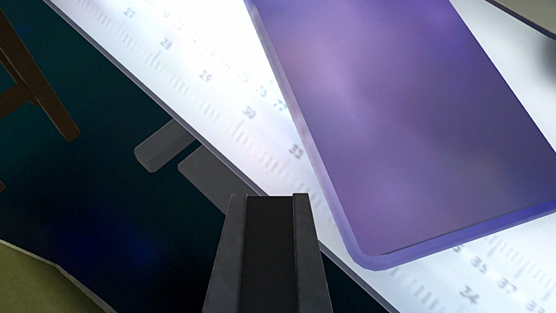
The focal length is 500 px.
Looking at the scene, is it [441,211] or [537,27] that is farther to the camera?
[537,27]

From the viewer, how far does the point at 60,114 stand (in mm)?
930

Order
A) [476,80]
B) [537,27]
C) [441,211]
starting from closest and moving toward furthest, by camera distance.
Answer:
[441,211], [476,80], [537,27]

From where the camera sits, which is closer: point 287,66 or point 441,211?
point 441,211

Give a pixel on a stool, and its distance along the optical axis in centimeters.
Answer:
(20,68), 80.2 centimeters

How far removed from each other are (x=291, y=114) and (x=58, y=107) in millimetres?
846

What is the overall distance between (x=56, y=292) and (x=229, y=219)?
0.431m

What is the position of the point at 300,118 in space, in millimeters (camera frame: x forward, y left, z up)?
(171, -8, 13)

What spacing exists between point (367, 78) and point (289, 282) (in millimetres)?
86

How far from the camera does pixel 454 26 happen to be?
190mm

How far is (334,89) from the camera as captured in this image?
176mm

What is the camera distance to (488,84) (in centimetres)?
17.7

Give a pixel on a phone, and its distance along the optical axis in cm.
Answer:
[382,124], 16.8 cm

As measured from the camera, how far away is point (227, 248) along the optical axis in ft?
0.428

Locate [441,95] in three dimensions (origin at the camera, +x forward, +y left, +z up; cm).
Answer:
(17.4, -5.7, 2.1)

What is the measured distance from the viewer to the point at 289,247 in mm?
132

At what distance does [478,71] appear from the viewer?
18.0 cm

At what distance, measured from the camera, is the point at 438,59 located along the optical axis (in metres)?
0.182
